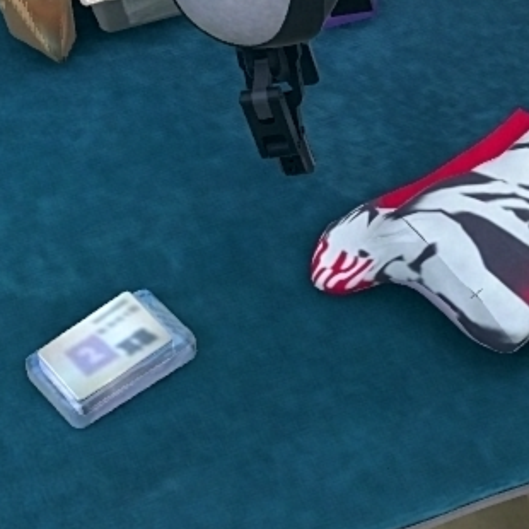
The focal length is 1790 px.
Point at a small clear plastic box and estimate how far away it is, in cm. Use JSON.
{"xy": [113, 360], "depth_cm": 118.7}
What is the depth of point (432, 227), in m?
1.188
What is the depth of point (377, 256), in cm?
120.6
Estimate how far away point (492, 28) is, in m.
1.371
